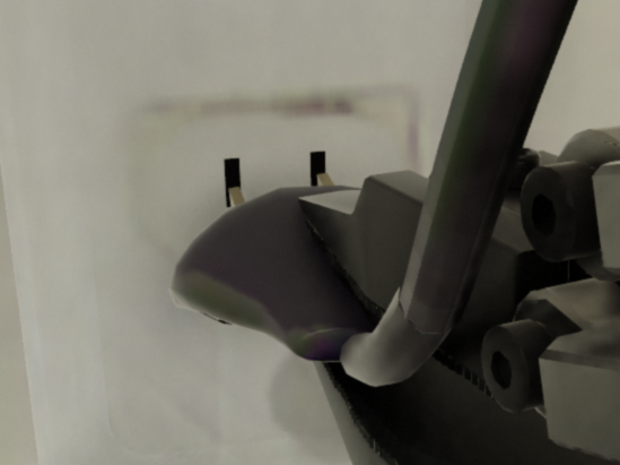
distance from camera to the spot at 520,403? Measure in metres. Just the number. 0.080
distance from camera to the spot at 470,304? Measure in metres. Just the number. 0.094
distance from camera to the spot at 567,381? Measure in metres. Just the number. 0.068
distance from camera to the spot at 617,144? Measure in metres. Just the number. 0.072
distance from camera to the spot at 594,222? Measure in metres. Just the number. 0.071
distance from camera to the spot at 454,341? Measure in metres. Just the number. 0.097
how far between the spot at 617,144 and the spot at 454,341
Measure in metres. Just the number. 0.030
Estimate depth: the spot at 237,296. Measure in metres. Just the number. 0.130
